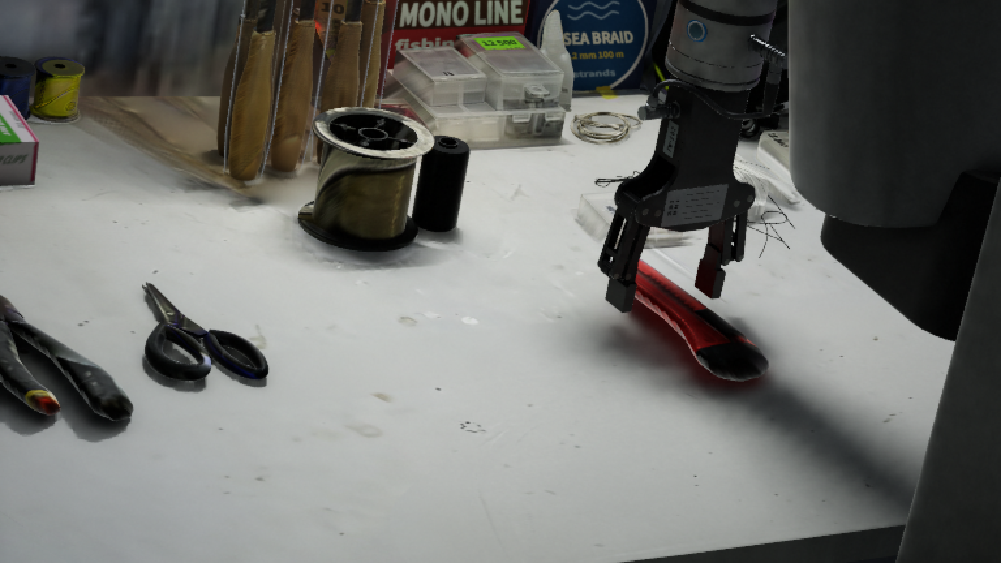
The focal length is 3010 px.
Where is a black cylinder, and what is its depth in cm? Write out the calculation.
Position in the image: (437, 163)
Endpoints: (431, 231), (449, 137)
Size in the image = √((449 − 431)² + (231 − 137)²) = 96 px
True size ≈ 6.1 cm
Distance = focal length × true size ÷ size in the image = 3010 × 6.1 ÷ 96 = 191.3 cm
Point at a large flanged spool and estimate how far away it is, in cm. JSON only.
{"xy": [348, 213], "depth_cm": 185.9}
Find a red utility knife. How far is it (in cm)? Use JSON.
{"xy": [712, 338], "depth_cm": 178.5}
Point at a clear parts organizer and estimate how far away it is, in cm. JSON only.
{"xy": [499, 124], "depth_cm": 203.7}
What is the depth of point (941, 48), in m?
1.420
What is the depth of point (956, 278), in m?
1.476
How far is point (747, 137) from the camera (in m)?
2.132
